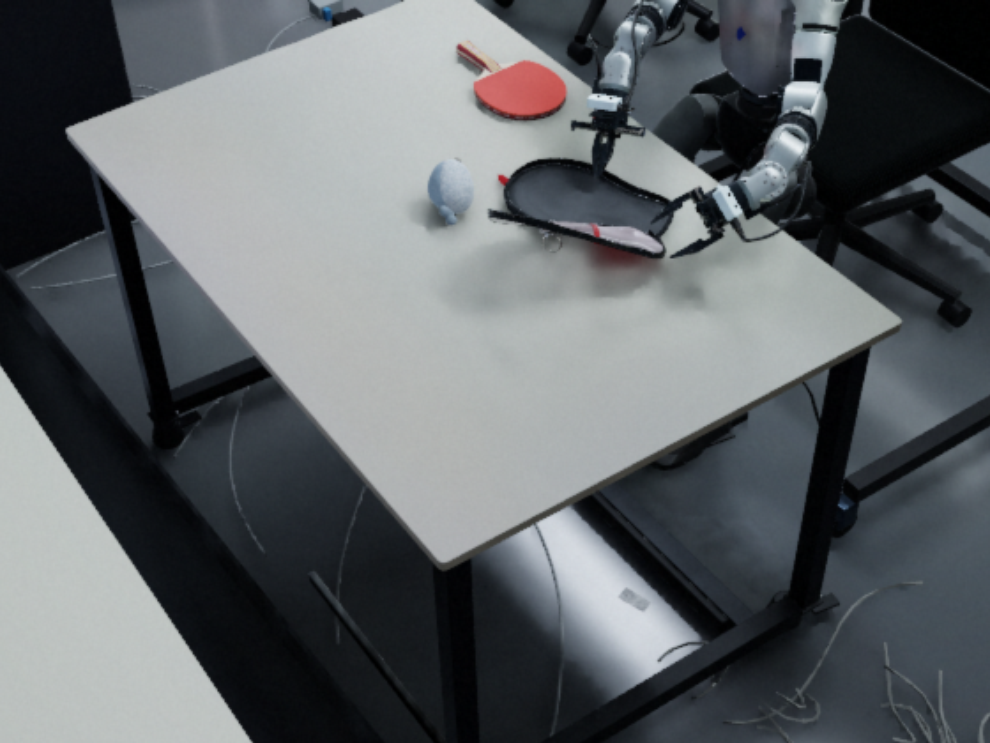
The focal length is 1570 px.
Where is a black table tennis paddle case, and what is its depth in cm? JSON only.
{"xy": [577, 200], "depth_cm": 253.2}
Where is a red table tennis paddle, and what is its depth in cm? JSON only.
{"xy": [538, 85], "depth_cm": 274.4}
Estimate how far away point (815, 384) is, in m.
3.313
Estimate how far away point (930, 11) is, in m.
3.302
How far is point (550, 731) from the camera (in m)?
2.738
